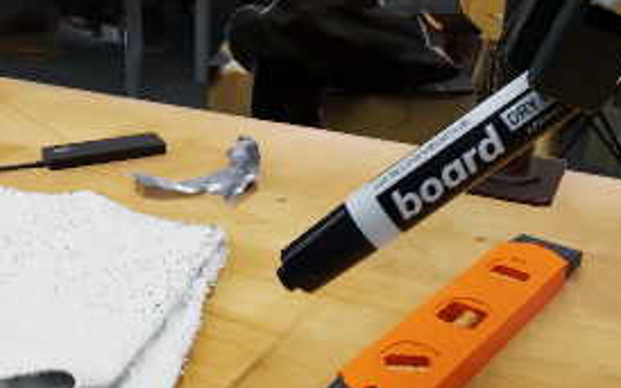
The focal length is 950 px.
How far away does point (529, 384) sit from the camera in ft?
1.561

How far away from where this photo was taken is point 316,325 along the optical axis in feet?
1.695

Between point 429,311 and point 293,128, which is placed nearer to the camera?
point 429,311

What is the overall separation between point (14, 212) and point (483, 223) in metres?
0.308

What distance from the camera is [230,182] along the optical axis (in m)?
0.682

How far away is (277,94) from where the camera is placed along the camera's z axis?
3.625ft

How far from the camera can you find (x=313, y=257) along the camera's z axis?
27.6 centimetres

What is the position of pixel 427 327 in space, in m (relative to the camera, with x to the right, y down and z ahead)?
(0.058, 0.067, 0.485)

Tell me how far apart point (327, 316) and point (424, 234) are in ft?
0.415

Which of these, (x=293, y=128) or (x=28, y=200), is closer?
(x=28, y=200)

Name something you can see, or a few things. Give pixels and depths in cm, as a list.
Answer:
- black usb hub [123,148]: 71.8 cm
- crumpled silver foil [236,171]: 69.5 cm

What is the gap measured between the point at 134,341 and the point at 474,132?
0.256 m

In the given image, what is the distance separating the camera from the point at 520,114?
26.3 centimetres

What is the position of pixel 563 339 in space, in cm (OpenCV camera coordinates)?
(13.3, 7.7, 51.6)

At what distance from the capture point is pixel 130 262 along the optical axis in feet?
1.814

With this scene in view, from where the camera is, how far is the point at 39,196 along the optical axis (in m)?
0.606

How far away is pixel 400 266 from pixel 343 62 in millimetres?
519

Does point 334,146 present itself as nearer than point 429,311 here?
No
